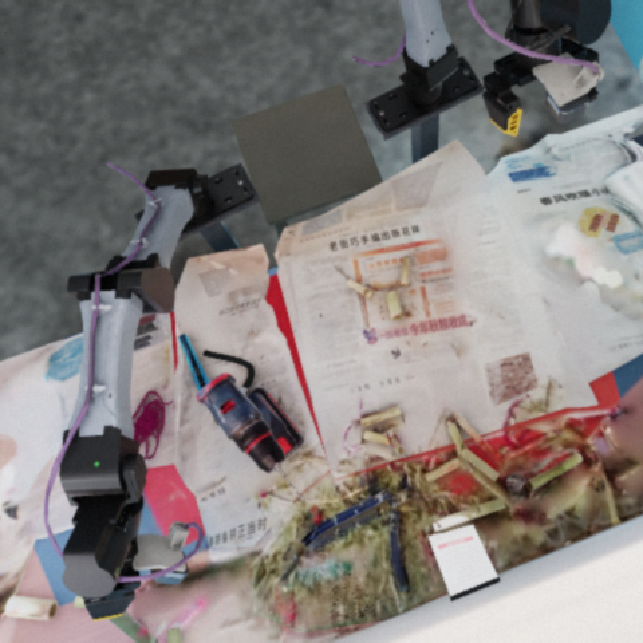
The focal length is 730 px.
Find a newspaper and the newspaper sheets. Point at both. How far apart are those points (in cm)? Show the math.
Newspaper: at (576, 236), depth ≈ 128.0 cm
Newspaper sheets: at (468, 328), depth ≈ 123.8 cm
Difference in the image plane ≈ 25.3 cm
Depth difference = 128.0 − 123.8 = 4.2 cm
Distance = √(difference in the image plane² + depth difference²) = √(25.3² + 4.2²) = 25.6 cm
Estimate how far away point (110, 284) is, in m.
0.956
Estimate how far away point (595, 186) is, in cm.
130.5
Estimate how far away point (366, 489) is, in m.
1.171
